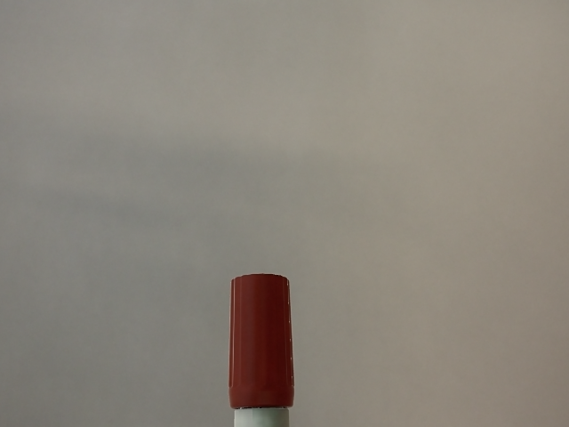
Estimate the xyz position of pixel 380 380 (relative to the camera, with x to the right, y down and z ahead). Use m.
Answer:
(0.038, 0.067, 0.264)

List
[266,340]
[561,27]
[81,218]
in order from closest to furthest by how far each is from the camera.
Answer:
1. [266,340]
2. [81,218]
3. [561,27]

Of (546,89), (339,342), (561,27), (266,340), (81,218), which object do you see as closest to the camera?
(266,340)

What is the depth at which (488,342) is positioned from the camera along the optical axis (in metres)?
0.273

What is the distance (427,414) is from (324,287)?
6.6 centimetres

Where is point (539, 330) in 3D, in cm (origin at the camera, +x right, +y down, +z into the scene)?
(10.7, 4.9, 27.7)

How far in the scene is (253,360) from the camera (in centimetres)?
14.9

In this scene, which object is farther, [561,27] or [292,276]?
[561,27]

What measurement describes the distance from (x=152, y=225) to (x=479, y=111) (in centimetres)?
17.5

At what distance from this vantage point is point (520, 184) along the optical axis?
1.030ft

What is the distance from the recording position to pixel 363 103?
33.7 centimetres

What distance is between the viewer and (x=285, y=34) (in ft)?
1.182

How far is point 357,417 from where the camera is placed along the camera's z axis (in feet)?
0.839

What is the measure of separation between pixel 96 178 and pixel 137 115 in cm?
4.1

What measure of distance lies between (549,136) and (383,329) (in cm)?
13.8

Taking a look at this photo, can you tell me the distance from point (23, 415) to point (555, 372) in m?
0.212

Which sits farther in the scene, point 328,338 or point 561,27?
point 561,27

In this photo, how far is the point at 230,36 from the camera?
358 mm

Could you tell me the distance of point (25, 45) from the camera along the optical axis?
35.1 centimetres

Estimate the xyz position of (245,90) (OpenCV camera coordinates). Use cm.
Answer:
(-2.0, -6.4, 33.9)

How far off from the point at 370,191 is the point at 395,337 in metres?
0.072

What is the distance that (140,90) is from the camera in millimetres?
337

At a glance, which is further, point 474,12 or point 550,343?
point 474,12
